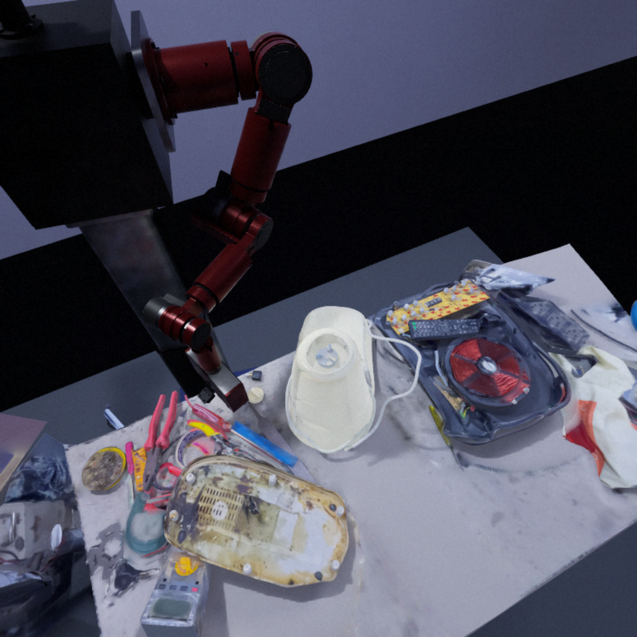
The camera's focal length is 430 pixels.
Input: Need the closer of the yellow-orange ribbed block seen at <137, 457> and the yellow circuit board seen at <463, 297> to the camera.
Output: The yellow-orange ribbed block
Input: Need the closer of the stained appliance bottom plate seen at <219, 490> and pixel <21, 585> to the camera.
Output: The stained appliance bottom plate seen at <219, 490>
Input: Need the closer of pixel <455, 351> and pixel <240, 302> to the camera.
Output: Pixel <455, 351>
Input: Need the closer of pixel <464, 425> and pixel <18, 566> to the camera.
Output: Pixel <464, 425>
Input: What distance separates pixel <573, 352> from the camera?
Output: 108.1 cm
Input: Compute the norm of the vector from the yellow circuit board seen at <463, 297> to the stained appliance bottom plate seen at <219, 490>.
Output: 77.1 cm
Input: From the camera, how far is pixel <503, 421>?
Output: 97.1 cm
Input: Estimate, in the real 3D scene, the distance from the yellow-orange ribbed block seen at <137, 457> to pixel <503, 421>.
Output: 83.8 cm
